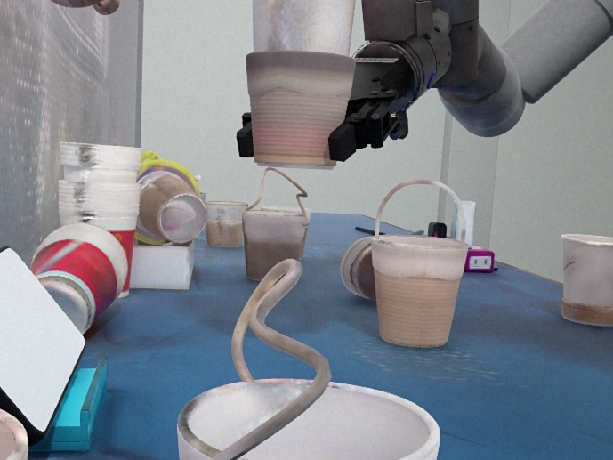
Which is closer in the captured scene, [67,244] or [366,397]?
[366,397]

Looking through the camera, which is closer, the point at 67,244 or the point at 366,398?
the point at 366,398

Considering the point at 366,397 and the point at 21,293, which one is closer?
the point at 366,397

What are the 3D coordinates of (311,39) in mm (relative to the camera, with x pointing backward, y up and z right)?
(-441, 110, 3)

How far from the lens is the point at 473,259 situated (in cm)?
97.1

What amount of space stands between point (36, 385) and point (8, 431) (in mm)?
164

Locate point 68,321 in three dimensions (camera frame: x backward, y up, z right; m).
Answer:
(-0.423, -0.053, -0.137)

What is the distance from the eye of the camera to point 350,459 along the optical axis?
0.22m

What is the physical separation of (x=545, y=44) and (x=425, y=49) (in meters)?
0.39

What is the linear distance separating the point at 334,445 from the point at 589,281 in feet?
1.66

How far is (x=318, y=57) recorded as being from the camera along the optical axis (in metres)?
0.44

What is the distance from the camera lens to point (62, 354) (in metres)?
0.37

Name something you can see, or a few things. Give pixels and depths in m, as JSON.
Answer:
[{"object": "ribbed tapered container", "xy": [286, 90], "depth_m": 0.443}, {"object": "white paper cup", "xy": [590, 302], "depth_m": 0.672}]

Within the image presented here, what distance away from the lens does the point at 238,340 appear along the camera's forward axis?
216 mm

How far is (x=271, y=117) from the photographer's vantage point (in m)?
0.45

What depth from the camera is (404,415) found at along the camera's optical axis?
0.21 meters

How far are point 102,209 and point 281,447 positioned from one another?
18.51 inches

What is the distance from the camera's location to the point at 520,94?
91.7 cm
